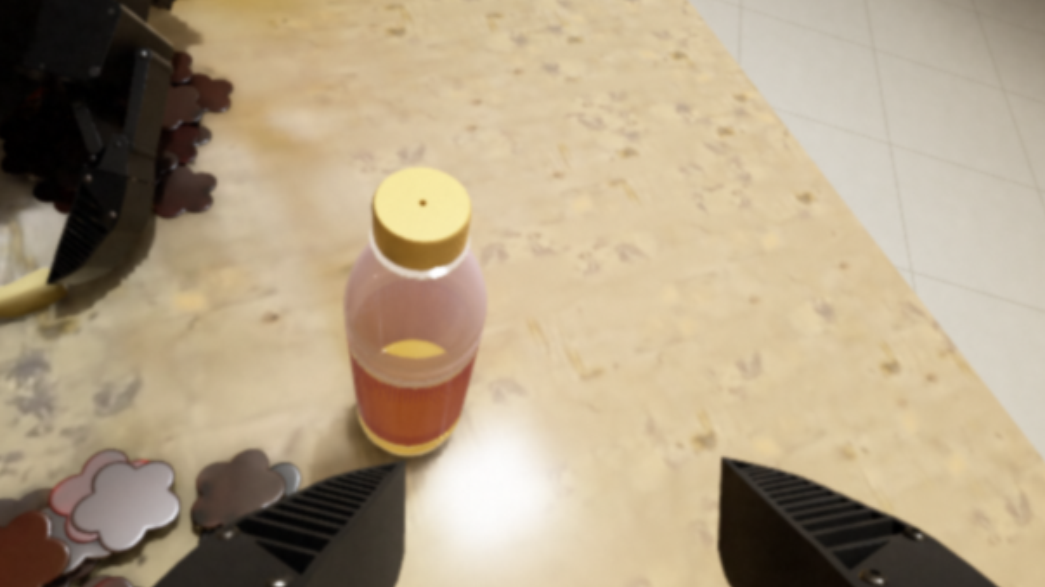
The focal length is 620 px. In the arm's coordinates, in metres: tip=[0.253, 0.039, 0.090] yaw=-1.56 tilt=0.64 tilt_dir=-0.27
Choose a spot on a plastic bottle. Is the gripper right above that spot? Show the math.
Plastic bottle: pixel (425, 326)
Spot straight below the gripper: (484, 574)
Error right in the image: about -0.040 m
Error up in the image: about 0.059 m
Image right, in the arm's axes = (cos(yaw), sin(yaw)) = (cos(-1.56), sin(-1.56)) = (0.011, -1.000)
Image up, in the arm's axes = (-sin(yaw), cos(yaw)) = (1.000, 0.011)
Move = error right * image right + error up * image up = -0.040 * (0.011, -1.000) + 0.059 * (1.000, 0.011) = (0.059, 0.041) m
New position = tip + move = (0.253, 0.039) + (0.059, 0.041) = (0.312, 0.080) m
Distance to move = sqrt(0.059^2 + 0.041^2) = 0.072 m
Lined up (within 0.02 m)? 0.072 >= 0.02, so no
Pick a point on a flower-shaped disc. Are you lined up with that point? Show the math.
Flower-shaped disc: pixel (66, 489)
Spot straight below the gripper: (484, 574)
Error right in the image: about -0.190 m
Error up in the image: about 0.029 m
Image right, in the arm's axes = (cos(yaw), sin(yaw)) = (cos(-1.56), sin(-1.56)) = (0.011, -1.000)
Image up, in the arm's axes = (-sin(yaw), cos(yaw)) = (1.000, 0.011)
Move = error right * image right + error up * image up = -0.190 * (0.011, -1.000) + 0.029 * (1.000, 0.011) = (0.027, 0.190) m
New position = tip + move = (0.253, 0.039) + (0.027, 0.190) = (0.280, 0.229) m
Distance to move = sqrt(0.027^2 + 0.190^2) = 0.192 m
Lined up (within 0.02 m)? 0.192 >= 0.02, so no
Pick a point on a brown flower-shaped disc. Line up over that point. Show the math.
Brown flower-shaped disc: pixel (208, 90)
Spot straight below the gripper: (484, 574)
Error right in the image: about -0.206 m
Error up in the image: about 0.299 m
Image right, in the arm's axes = (cos(yaw), sin(yaw)) = (cos(-1.56), sin(-1.56)) = (0.011, -1.000)
Image up, in the arm's axes = (-sin(yaw), cos(yaw)) = (1.000, 0.011)
Move = error right * image right + error up * image up = -0.206 * (0.011, -1.000) + 0.299 * (1.000, 0.011) = (0.297, 0.209) m
New position = tip + move = (0.253, 0.039) + (0.297, 0.209) = (0.550, 0.248) m
Distance to move = sqrt(0.297^2 + 0.209^2) = 0.363 m
Lined up before moving (within 0.02 m)? 0.363 >= 0.02, so no
